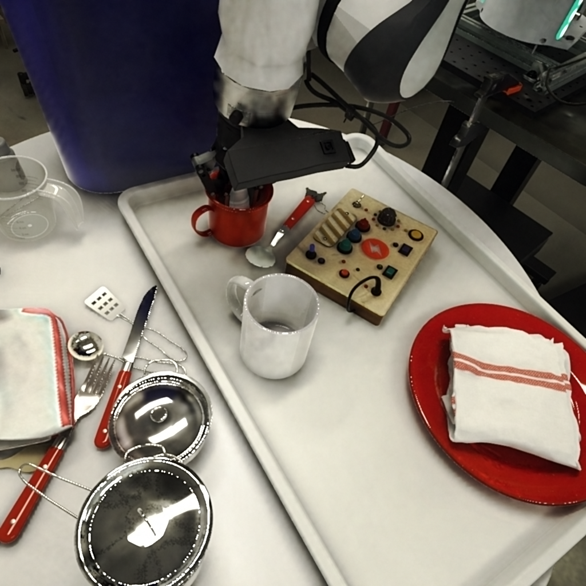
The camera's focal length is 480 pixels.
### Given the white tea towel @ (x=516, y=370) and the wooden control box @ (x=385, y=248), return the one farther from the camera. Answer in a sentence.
In this photo, of the white tea towel @ (x=516, y=370) and the wooden control box @ (x=385, y=248), the more distant one is the wooden control box.

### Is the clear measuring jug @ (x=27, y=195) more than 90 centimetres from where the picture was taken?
No.

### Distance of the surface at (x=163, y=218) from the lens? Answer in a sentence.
From the viewpoint of this photo, the surface at (x=163, y=218) is 68.8 centimetres away.

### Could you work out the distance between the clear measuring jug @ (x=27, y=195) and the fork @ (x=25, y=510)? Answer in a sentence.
The distance separating the clear measuring jug @ (x=27, y=195) and the fork @ (x=25, y=510) is roughly 35.2 centimetres.

